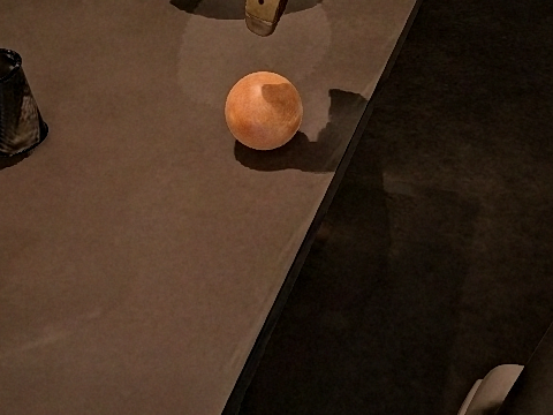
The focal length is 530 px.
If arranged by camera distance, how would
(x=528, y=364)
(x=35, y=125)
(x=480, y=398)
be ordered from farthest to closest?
(x=480, y=398) → (x=528, y=364) → (x=35, y=125)

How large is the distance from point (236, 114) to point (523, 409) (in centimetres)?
56.6

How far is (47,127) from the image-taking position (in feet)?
2.193

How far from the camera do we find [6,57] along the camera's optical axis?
2.059 ft

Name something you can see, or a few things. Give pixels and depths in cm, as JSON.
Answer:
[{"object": "orange", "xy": [269, 119], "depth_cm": 54.9}]

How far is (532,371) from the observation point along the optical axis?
0.713 metres

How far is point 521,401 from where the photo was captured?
74.4cm

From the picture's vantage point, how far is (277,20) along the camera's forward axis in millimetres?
499

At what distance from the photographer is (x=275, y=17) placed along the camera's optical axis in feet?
1.628

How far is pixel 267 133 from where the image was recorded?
55.7 cm

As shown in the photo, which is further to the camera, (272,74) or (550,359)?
(550,359)

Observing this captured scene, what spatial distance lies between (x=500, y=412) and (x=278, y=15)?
2.281 feet

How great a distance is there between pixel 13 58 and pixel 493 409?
93.9 cm

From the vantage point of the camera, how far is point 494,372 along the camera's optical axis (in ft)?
3.406

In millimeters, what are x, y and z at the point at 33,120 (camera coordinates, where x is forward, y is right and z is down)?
(630, -295, -106)

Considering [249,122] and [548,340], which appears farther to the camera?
[548,340]

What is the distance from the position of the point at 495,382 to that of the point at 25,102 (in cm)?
93.3

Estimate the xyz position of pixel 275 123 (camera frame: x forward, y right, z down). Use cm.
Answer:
(55.3, -0.1, -8.7)
